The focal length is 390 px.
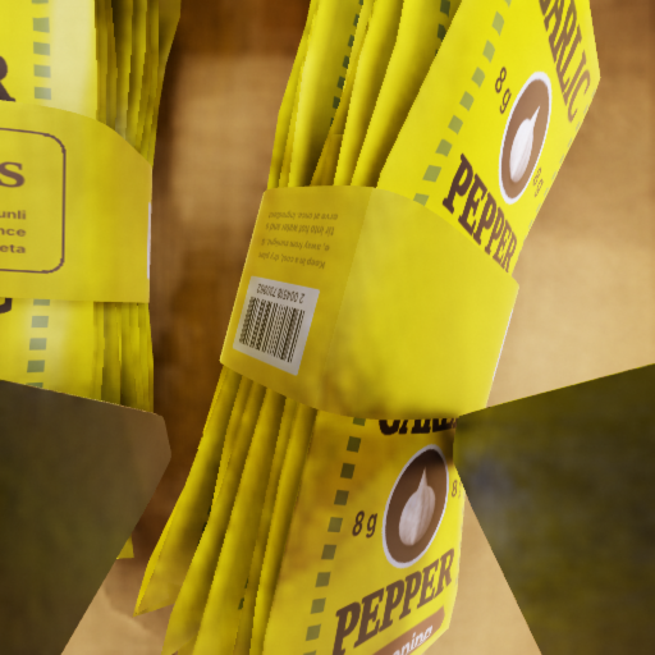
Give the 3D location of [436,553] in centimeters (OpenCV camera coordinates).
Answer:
(2.4, 4.9, 8.5)

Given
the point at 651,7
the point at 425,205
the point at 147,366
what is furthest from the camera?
the point at 651,7

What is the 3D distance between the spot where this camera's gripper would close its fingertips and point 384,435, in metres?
0.025

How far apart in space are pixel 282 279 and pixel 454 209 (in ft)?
0.104

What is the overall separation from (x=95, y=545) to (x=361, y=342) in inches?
2.06

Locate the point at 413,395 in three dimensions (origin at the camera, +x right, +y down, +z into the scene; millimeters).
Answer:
(15, 12, 68)

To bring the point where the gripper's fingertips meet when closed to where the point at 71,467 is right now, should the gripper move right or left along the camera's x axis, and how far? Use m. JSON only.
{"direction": "left", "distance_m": 0.033}

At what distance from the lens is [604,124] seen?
0.421 ft

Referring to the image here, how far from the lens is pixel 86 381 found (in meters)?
0.076

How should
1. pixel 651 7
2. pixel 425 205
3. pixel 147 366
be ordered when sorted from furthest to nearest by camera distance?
1. pixel 651 7
2. pixel 147 366
3. pixel 425 205

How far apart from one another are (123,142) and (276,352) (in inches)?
2.21

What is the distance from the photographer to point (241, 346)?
7.0cm

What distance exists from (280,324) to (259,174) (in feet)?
0.239

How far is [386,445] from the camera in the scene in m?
0.068

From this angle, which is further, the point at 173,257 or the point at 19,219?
the point at 173,257

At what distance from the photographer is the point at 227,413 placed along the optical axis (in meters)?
0.076

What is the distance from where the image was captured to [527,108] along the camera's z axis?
0.237ft

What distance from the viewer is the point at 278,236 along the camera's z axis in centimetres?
6.8

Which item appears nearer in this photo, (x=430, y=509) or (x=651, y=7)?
(x=430, y=509)

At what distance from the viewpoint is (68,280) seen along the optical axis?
0.071 meters

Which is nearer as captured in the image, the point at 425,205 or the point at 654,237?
the point at 425,205

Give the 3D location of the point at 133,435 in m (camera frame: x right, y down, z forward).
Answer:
(-0.035, 0.020, 0.072)

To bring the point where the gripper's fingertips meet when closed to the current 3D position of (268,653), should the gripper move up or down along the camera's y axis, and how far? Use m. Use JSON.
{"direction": "down", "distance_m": 0.023}

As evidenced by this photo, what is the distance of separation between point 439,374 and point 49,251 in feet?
0.241

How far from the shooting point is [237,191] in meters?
0.119

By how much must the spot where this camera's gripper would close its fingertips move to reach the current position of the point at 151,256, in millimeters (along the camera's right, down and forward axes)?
(-49, -45, 30)

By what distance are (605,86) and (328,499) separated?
153mm
